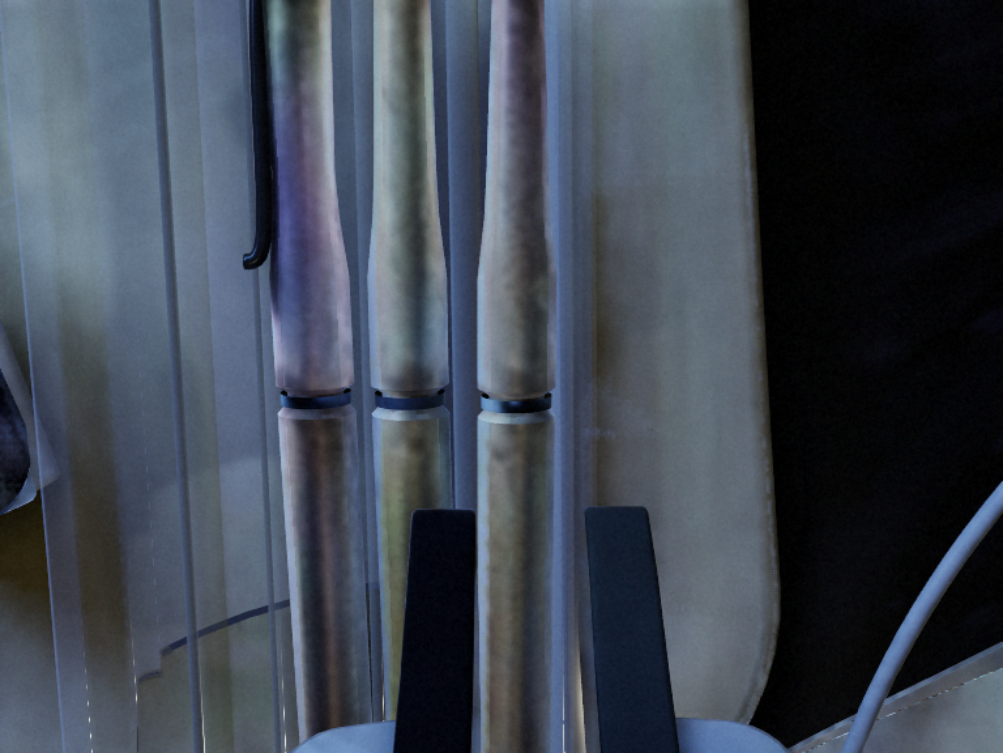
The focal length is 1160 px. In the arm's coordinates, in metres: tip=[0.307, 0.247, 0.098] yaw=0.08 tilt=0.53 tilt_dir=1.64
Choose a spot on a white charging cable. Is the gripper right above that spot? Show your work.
White charging cable: at (946, 574)
Going straight down, the gripper lands at: (526, 519)
Offset right in the image ≈ 0.064 m
Offset up in the image ≈ -0.014 m
Image right, in the arm's axes = (cos(yaw), sin(yaw)) = (cos(0.08), sin(0.08)) = (0.997, 0.080)
Image up, in the arm's axes = (-sin(yaw), cos(yaw)) = (-0.080, 0.997)
Move = offset right × image right + offset up × image up = 0.064 × (0.997, 0.080) + (-0.014) × (-0.080, 0.997) = (0.065, -0.009) m
Target = tip + move = (0.307, 0.247) + (0.065, -0.009) = (0.372, 0.238) m
Length of the move = √(0.065² + (-0.009)²) = 0.066 m
Lined up (within 0.02 m)? 0.066 ≥ 0.02, so no
